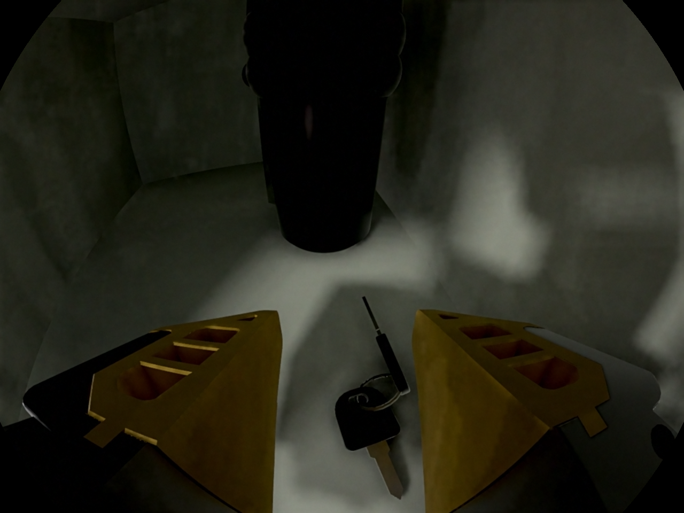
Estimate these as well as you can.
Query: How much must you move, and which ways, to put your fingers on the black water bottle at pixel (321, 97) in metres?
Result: left 0.011; up 0.074; forward 0.057
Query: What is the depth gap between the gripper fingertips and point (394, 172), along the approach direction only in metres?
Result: 0.143
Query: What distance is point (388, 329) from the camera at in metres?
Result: 0.127
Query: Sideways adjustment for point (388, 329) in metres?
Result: right 0.022
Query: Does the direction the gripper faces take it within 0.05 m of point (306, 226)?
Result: Yes
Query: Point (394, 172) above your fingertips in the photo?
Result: Yes
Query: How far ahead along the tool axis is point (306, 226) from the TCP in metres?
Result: 0.082
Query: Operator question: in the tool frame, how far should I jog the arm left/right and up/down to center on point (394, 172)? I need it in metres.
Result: right 0.039; up 0.030
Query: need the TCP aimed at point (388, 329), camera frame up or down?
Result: down
